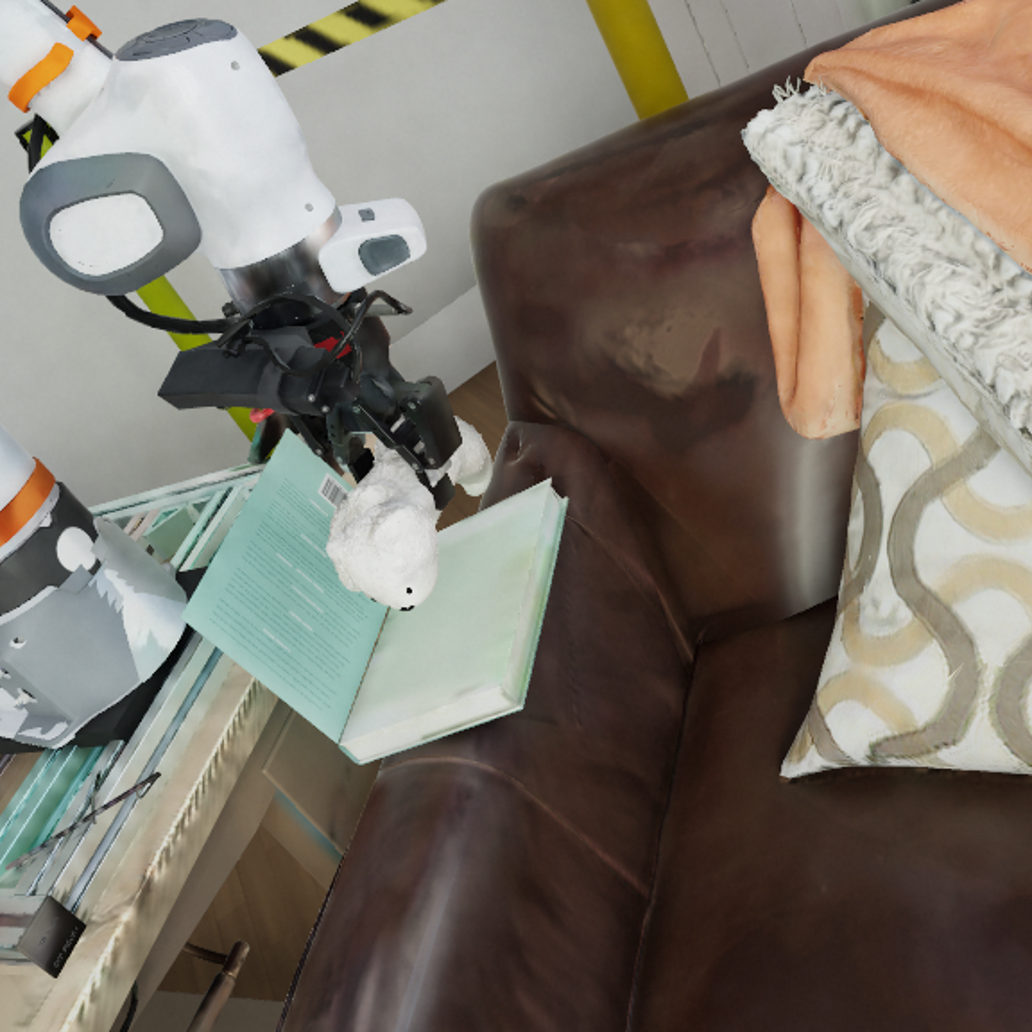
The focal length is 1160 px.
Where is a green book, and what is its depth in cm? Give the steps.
Location: (316, 624)
Opposite edges: (208, 569), (538, 639)
Size in pixels = √((538 − 208)² + (639 − 569)²) = 337 px
Actual size ≈ 25.4 cm
Depth = focal length × actual size / size in pixels = 1160 × 25.4 / 337 = 87.4 cm
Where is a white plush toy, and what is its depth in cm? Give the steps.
Location: (387, 513)
Opposite edges: (359, 591), (422, 485)
Size in pixels = √((422 − 359)² + (591 − 485)²) = 123 px
Actual size ≈ 8.7 cm
Depth = focal length × actual size / size in pixels = 1160 × 8.7 / 123 = 82.0 cm
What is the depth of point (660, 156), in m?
1.021
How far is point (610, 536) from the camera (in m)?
1.046
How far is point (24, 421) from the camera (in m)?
2.517
